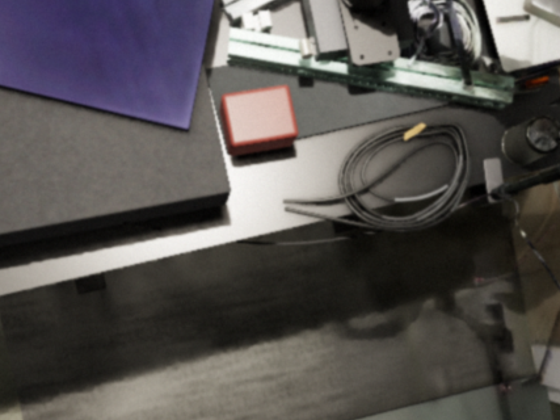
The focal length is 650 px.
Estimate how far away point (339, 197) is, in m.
0.957
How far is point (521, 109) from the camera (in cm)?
103.7
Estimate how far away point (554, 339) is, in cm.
188.7
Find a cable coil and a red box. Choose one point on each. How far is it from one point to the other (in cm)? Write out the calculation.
Cable coil: at (436, 129), depth ≈ 100.2 cm
Red box: at (259, 113), depth ≈ 87.8 cm
Gap in the image plane ≈ 26.4 cm
Depth gap = 100.2 - 87.8 = 12.4 cm
Distance = √(gap in the image plane² + depth gap²) = √(26.4² + 12.4²) = 29.2 cm
